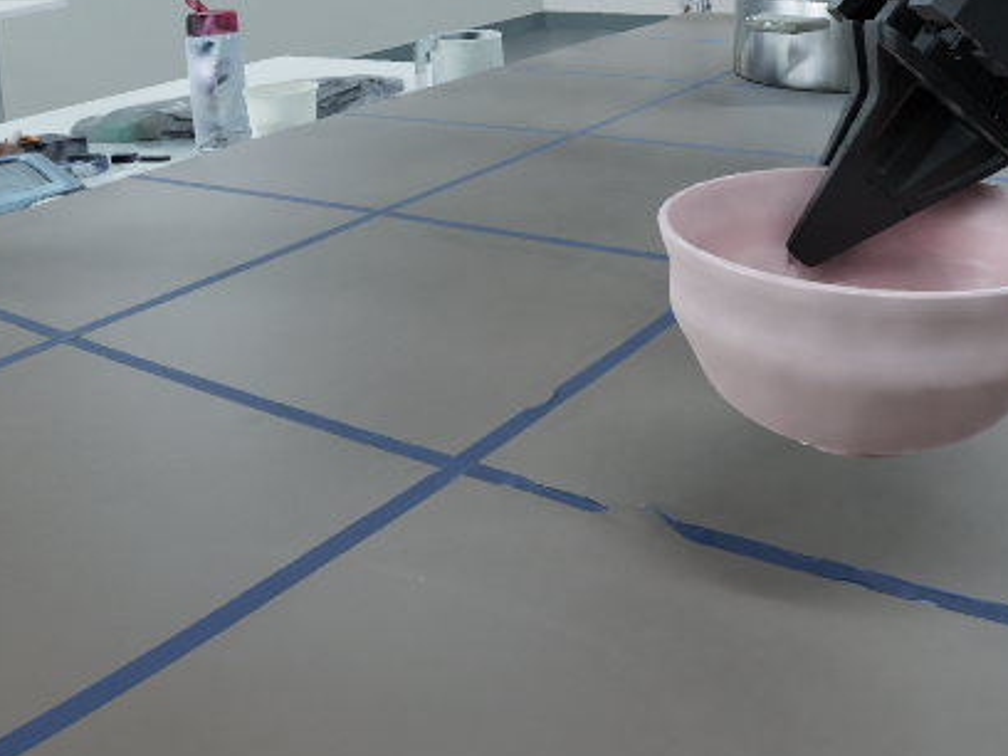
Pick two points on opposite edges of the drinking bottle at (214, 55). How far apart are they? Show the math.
Actual size ≈ 13.0 cm
Edges: (210, 10), (222, 130)
Size in the image = √((222 − 210)² + (130 − 10)²) = 121 px
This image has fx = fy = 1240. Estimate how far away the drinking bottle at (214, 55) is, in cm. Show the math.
Depth = focal length × actual size / size in the image = 1240 × 13.0 / 121 = 133.2 cm
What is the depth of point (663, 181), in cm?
78.7
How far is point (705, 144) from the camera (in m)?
0.875
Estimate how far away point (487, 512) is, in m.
0.404
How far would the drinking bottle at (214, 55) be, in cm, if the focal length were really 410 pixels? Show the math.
Depth = focal length × actual size / size in the image = 410 × 13.0 / 121 = 44.0 cm
